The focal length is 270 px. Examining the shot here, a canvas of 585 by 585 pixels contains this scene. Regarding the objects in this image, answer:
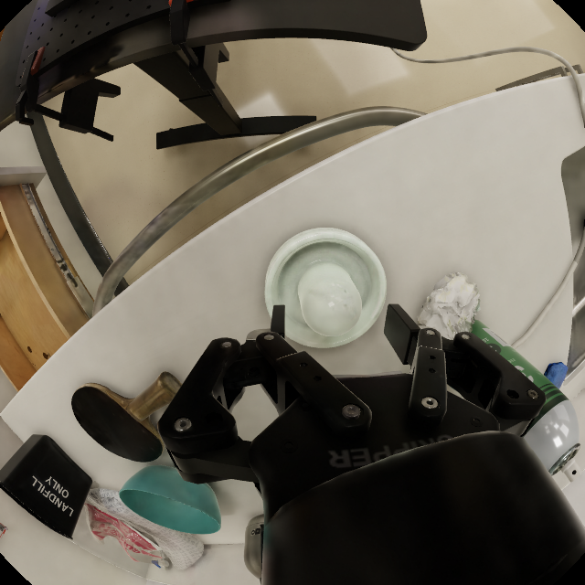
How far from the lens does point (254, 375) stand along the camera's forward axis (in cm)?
11.7

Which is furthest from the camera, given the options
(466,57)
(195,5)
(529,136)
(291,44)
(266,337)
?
(291,44)

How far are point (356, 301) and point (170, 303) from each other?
0.554 ft

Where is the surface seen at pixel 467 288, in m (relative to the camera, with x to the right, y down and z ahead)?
(0.160, -0.004, 0.211)

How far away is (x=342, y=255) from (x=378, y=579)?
21.0cm

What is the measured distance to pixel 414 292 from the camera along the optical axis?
23.6 cm

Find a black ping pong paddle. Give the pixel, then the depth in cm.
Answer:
[133,436], 29.1 cm

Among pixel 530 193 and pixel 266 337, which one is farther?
pixel 530 193

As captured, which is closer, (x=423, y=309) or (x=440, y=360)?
(x=440, y=360)

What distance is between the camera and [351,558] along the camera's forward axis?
0.024 metres

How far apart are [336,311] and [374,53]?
48.63 inches

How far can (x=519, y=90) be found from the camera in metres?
0.156

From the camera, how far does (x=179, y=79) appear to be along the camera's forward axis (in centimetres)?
35.9

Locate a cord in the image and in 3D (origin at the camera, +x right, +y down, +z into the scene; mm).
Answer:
[478,56], at (322, -410, 256)

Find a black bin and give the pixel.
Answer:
(47, 468)

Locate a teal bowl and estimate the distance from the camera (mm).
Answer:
[163,506], 345 mm

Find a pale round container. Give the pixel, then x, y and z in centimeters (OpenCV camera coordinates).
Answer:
[306,278], at (1.1, -1.1, 20.4)

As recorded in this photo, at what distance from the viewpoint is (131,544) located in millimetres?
331

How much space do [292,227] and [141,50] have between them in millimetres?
244

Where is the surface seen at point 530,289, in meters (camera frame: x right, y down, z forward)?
(0.287, -0.004, 0.236)

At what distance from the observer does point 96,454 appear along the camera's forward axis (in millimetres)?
340

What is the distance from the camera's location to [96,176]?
0.944 metres
